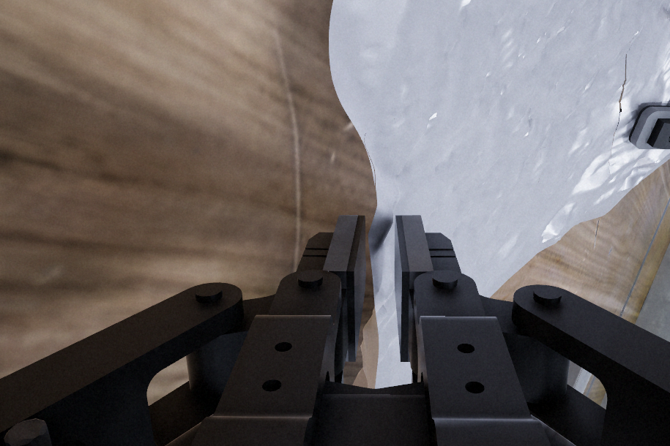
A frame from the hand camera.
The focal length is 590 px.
(1) Between point <471, 31> and point <415, 127>, which sits closer to the tool tip?
Solution: Point <415, 127>.
(2) From the camera, how far is point <230, 131>? A rough figure will do.
Solution: 6in.
(3) Point <230, 131>, relative to the gripper: left side or right side?
Solution: Left.
